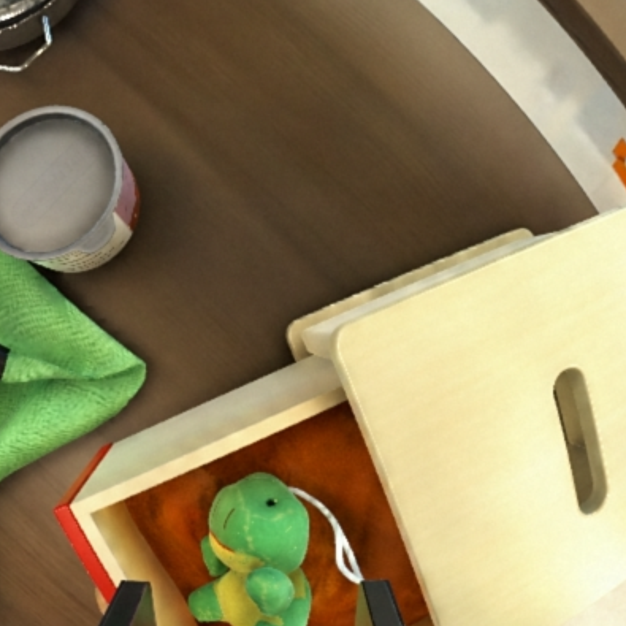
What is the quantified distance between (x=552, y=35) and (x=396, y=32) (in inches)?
44.12

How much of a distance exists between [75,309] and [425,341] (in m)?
0.16

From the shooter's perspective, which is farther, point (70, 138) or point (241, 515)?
point (70, 138)

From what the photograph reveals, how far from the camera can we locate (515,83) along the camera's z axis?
1.07 m

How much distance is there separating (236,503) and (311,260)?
0.456ft

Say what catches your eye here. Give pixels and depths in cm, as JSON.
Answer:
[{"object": "wooden box", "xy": [488, 351], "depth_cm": 16.1}]

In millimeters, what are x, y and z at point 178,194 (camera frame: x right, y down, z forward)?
(-65, -60, 250)

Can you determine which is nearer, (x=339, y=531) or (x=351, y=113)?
(x=339, y=531)

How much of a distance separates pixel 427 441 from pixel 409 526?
0.03 meters

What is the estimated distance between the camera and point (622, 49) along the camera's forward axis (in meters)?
0.16

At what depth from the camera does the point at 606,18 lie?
156 mm

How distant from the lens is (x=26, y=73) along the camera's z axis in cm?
23.4

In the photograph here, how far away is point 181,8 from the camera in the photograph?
25.1cm

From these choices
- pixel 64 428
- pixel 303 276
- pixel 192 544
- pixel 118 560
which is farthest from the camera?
pixel 303 276

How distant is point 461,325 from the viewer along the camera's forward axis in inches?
6.26

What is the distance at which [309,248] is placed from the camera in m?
0.26

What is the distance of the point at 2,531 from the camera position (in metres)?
0.23

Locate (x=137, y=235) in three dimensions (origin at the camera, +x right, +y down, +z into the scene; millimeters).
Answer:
(-85, -40, 245)
